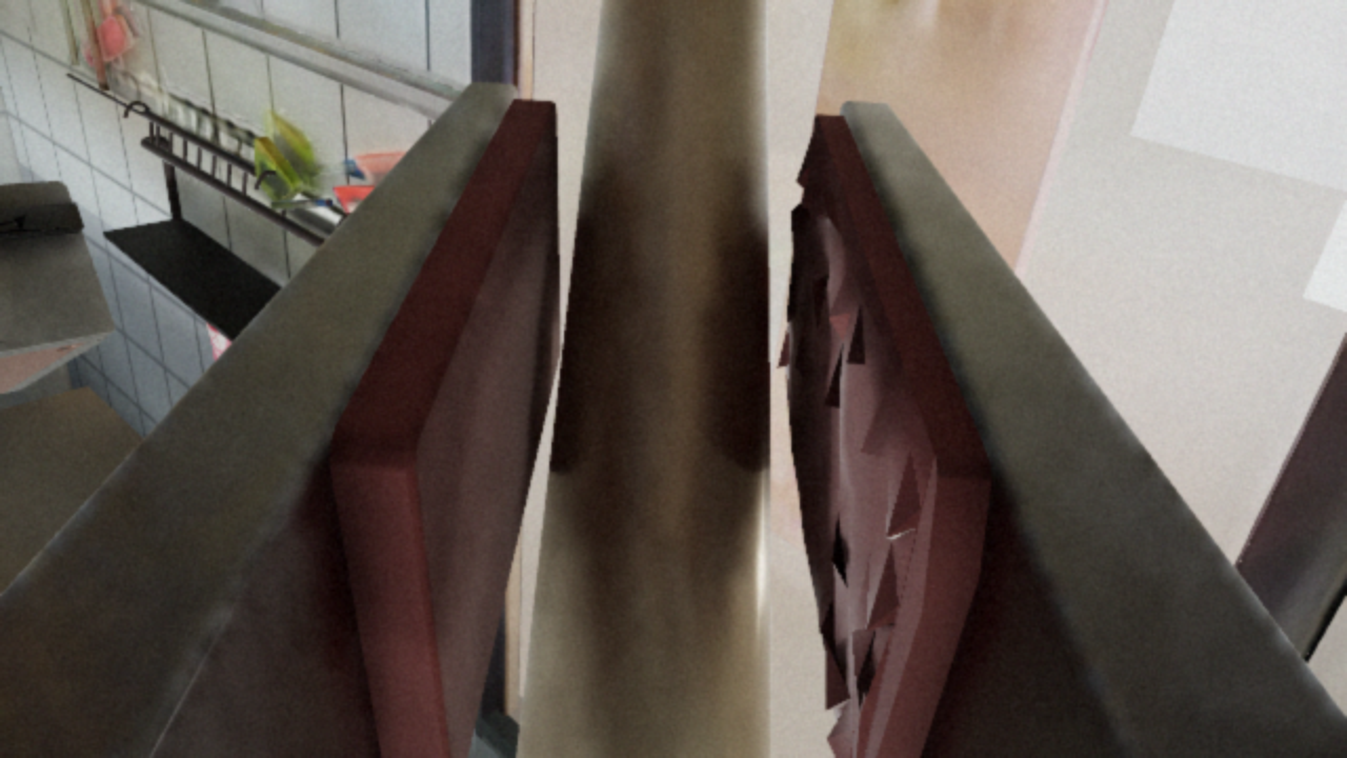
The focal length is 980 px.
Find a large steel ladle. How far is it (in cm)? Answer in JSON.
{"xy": [664, 293], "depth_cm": 6.5}
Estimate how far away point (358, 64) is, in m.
0.954
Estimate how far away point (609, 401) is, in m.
0.063
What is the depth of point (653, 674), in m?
0.057
